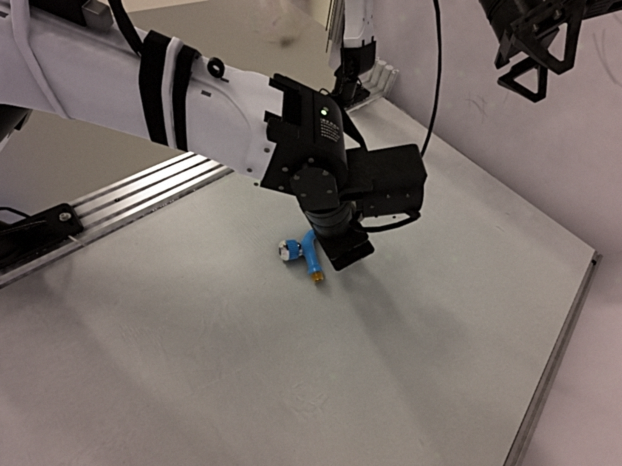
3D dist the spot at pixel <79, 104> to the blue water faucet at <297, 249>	322 mm
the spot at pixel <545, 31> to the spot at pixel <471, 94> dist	328 mm
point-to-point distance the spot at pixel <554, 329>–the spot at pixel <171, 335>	717 mm
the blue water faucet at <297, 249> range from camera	413 mm
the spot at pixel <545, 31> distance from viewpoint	298 mm
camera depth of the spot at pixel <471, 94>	590 mm
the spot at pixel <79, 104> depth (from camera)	130 mm
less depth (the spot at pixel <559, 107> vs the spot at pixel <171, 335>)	the spot at pixel <171, 335>
